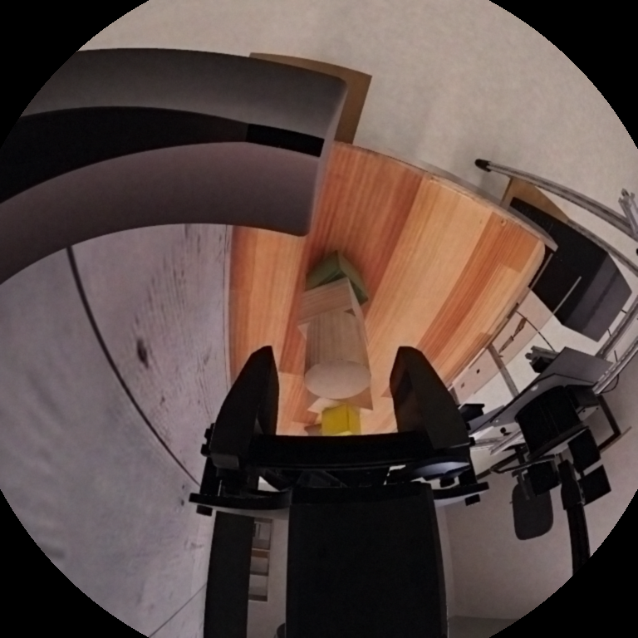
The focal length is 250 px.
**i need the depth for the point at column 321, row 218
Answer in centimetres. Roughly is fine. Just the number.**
15

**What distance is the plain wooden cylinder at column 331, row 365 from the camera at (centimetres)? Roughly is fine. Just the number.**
10

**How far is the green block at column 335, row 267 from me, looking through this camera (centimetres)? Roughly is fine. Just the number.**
14

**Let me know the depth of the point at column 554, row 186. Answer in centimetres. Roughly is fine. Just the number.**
27

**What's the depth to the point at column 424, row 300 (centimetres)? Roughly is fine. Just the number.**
18

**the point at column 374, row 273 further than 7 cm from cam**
Yes.

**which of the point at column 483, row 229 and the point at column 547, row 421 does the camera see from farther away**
point at column 547, row 421

